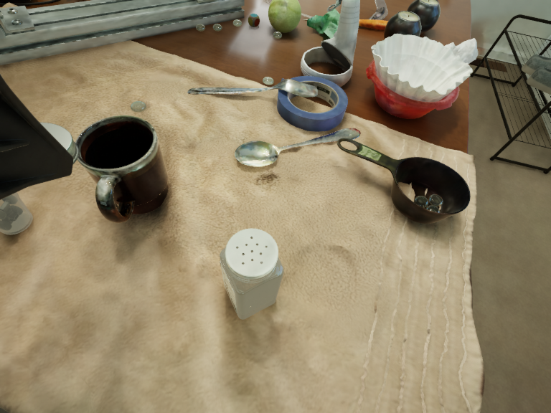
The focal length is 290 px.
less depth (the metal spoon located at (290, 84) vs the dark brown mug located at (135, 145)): The dark brown mug
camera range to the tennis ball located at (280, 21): 566mm
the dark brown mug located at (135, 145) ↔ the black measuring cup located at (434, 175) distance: 369mm
